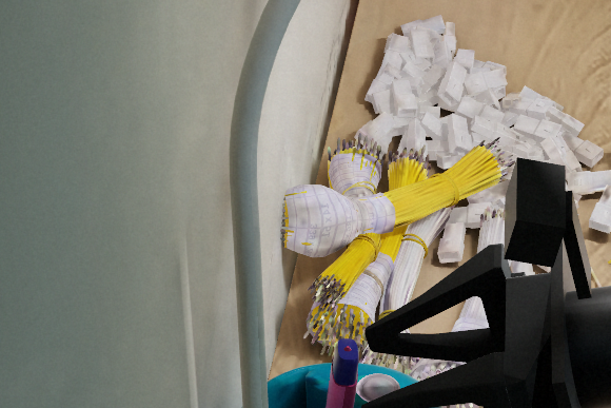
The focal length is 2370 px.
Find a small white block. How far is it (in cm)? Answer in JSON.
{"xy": [569, 123], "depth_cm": 145.3}
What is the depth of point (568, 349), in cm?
108.0
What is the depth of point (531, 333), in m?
1.085
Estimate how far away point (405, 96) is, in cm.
147.6
